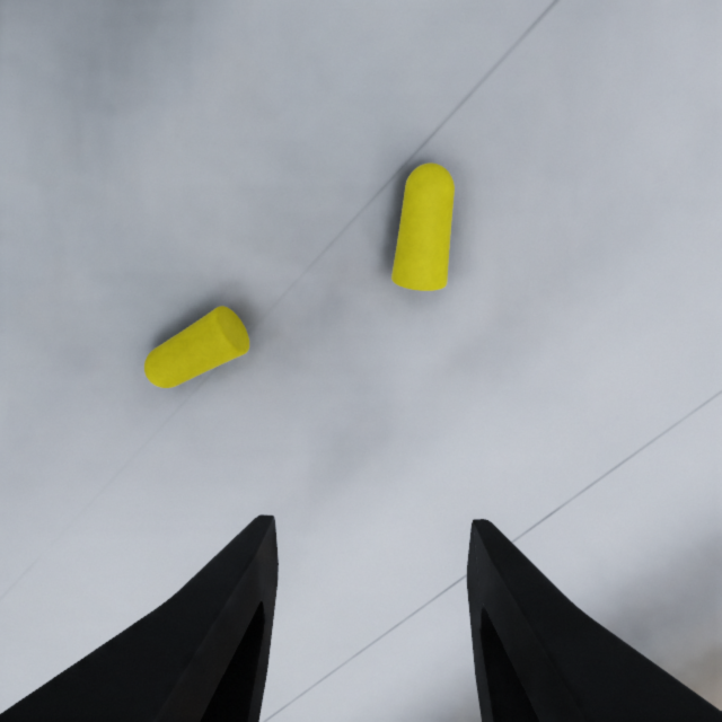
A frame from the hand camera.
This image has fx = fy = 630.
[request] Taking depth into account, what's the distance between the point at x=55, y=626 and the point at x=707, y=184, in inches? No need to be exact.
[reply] Approximately 8 inches
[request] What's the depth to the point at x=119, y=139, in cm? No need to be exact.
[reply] Approximately 12 centimeters
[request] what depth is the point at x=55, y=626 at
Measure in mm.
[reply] Approximately 187 millimeters
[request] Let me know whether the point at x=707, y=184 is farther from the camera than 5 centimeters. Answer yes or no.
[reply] Yes
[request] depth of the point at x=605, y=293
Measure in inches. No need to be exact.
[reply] Approximately 5 inches
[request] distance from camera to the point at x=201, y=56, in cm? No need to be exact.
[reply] Approximately 12 centimeters
